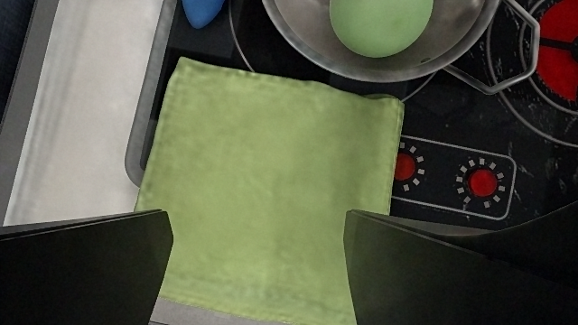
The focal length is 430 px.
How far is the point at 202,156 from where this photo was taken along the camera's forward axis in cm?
18.6

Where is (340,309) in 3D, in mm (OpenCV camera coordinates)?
(22, 61, 180)

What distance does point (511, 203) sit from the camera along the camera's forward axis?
0.19 meters

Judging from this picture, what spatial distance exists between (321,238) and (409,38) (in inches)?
3.50

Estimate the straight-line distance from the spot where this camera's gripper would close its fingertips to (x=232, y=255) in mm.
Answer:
72

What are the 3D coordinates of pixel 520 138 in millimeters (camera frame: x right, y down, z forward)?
(105, -11, 195)

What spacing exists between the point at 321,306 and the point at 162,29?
14.3 cm

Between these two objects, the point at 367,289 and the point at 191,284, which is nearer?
the point at 367,289

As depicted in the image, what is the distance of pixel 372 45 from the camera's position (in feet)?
0.56

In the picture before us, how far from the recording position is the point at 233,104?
18.8 centimetres

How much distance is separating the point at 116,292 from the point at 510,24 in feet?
0.66

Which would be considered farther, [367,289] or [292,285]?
[292,285]

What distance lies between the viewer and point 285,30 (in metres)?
0.17

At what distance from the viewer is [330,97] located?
188 millimetres

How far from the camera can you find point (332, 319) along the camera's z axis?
0.593ft

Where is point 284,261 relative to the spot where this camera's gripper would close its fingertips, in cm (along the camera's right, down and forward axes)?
(0.6, 2.6, 6.8)

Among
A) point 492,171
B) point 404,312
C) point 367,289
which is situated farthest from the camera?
point 492,171

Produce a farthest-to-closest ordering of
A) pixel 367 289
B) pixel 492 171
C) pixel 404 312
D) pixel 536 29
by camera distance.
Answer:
pixel 492 171 → pixel 536 29 → pixel 367 289 → pixel 404 312

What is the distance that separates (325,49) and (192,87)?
61mm

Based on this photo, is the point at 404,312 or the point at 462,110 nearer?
the point at 404,312

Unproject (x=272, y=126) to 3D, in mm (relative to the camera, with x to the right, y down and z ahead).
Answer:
(-7, -15, 186)

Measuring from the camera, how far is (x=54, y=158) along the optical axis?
19.8 cm

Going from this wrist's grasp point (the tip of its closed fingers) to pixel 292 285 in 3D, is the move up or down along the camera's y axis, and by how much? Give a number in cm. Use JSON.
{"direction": "down", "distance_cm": 3.6}

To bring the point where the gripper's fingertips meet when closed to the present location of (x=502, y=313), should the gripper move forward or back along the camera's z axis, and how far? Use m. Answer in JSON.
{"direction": "back", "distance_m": 0.080}

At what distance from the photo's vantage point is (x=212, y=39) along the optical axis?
7.84 inches

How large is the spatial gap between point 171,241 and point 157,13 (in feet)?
0.43

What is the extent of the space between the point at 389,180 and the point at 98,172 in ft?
0.43
